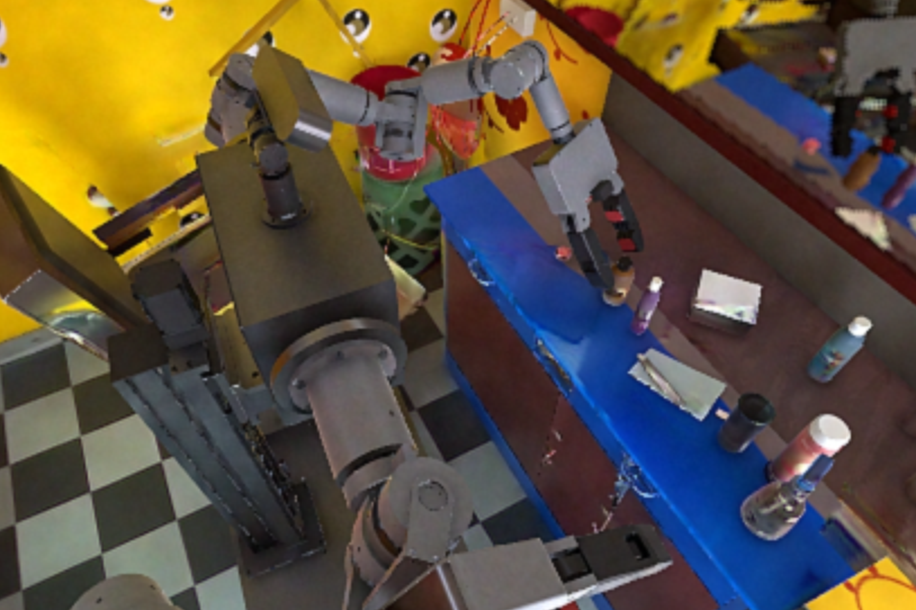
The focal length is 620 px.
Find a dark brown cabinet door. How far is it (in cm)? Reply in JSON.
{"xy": [503, 356], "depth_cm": 166.4}
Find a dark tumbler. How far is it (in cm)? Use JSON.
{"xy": [739, 431], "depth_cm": 105.9}
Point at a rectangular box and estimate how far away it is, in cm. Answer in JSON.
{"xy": [728, 302], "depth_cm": 125.8}
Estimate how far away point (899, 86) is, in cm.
101.2
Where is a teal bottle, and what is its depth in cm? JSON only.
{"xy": [831, 363], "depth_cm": 115.3}
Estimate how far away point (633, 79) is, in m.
1.54
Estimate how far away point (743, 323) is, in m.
1.24
